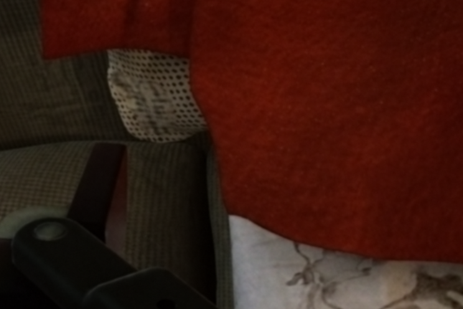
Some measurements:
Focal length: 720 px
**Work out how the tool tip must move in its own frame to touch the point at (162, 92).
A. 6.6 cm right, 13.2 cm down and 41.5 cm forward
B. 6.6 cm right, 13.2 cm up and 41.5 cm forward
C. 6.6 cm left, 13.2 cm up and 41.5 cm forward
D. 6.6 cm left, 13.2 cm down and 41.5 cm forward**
D.

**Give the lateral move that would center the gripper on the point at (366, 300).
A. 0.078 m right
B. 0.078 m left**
A.

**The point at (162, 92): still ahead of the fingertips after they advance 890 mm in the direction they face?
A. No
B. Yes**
A.

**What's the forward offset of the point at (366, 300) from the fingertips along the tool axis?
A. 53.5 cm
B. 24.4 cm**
B.

